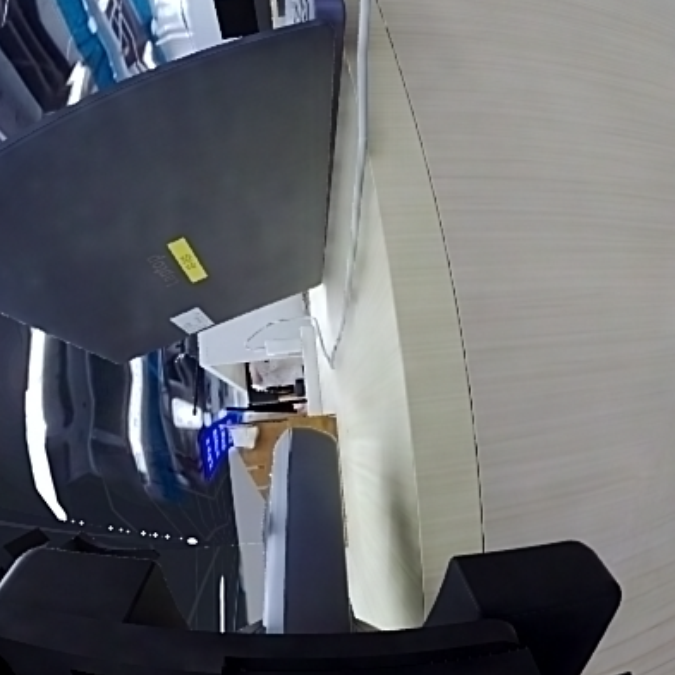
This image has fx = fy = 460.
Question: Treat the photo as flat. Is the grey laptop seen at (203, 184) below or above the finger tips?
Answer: Above

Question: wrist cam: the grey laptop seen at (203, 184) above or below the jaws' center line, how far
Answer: 155 mm up

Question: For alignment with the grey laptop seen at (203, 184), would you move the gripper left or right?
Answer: Left

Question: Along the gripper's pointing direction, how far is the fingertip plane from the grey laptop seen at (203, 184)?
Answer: Approximately 157 mm

